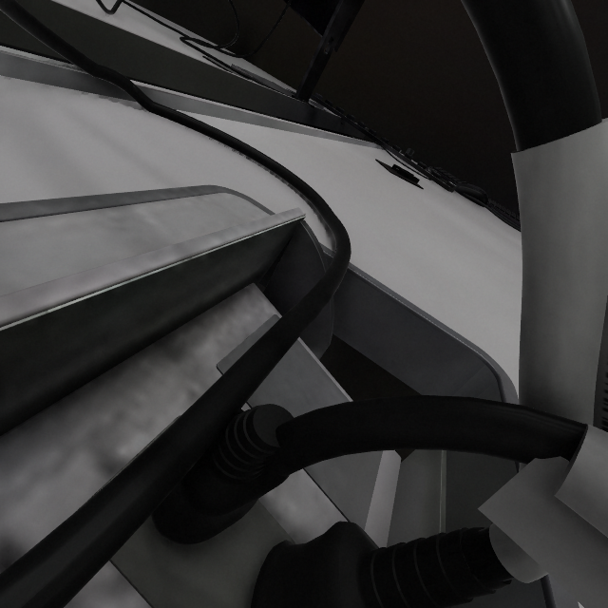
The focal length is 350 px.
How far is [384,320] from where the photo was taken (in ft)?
0.530

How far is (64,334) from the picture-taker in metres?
0.064

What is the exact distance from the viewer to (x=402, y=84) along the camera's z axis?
5.469 ft

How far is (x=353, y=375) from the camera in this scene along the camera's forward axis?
136.8cm

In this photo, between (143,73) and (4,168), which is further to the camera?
(143,73)

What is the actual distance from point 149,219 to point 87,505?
8.9 cm

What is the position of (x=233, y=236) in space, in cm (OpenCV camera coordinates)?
(-2.1, -2.0, 10.5)

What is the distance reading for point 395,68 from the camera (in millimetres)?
1655

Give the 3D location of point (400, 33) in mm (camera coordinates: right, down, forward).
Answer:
(443, -1242, 1601)

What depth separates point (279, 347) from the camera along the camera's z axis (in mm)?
80

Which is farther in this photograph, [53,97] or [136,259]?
[53,97]

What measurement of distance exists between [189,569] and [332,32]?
3.176 feet

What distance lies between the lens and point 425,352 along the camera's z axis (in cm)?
16.0

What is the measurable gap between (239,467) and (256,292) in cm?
10.6

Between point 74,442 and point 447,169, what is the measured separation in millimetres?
1942

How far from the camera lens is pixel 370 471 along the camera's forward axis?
145 millimetres

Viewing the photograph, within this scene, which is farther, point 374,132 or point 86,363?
point 374,132
